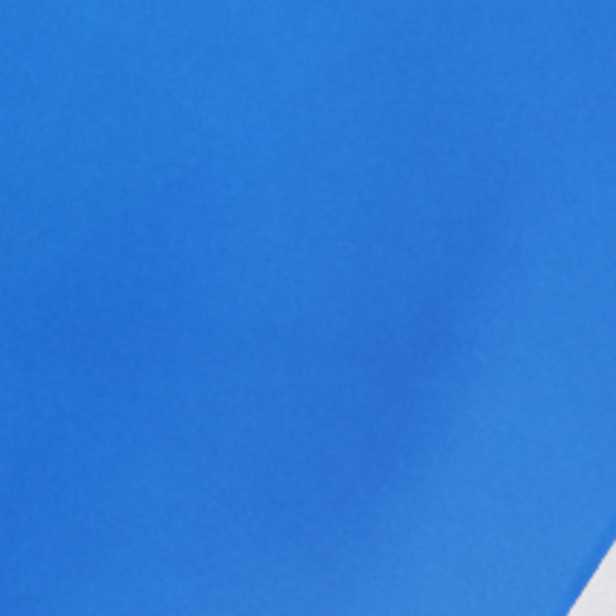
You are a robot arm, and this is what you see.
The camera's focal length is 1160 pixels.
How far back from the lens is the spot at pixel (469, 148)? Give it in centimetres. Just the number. 18.2
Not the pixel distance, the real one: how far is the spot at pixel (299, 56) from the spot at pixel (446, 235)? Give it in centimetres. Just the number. 3.9
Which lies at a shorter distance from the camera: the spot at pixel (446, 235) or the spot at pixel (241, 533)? spot at pixel (446, 235)
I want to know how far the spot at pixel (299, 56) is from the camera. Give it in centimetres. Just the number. 17.8
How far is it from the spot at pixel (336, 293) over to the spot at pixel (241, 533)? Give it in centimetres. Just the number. 6.2
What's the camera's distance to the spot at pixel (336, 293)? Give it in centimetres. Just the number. 20.1
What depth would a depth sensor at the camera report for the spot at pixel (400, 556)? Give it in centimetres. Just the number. 23.4
